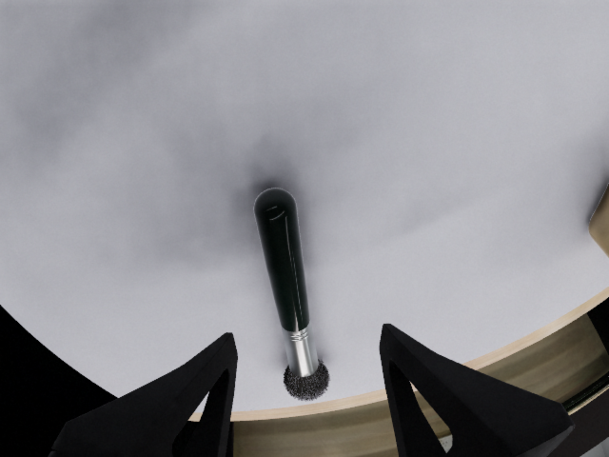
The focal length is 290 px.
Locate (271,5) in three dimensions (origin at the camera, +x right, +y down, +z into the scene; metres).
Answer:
(-0.011, -0.075, 0.075)

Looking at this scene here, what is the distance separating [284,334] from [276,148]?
10.0 cm

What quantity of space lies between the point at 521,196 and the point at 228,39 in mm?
157

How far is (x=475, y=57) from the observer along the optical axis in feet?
0.28

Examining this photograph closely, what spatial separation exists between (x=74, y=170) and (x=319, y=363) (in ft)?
0.62

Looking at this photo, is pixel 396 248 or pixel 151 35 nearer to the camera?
pixel 151 35

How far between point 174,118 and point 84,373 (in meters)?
0.36

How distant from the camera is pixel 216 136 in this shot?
10.3 cm

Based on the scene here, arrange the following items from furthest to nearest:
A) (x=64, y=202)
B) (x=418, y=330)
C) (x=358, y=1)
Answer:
(x=418, y=330)
(x=64, y=202)
(x=358, y=1)

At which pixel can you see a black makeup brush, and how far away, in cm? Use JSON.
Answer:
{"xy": [295, 325], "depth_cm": 14.1}

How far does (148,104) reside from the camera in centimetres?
9.3

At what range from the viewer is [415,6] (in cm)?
7.4

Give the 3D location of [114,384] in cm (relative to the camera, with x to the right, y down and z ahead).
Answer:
(-23.4, 19.2, 26.0)

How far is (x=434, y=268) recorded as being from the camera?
149 millimetres

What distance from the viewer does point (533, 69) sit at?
83 mm

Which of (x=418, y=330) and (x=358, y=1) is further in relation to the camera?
(x=418, y=330)

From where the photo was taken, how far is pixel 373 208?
12.5cm

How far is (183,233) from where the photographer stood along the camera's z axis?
0.13 meters
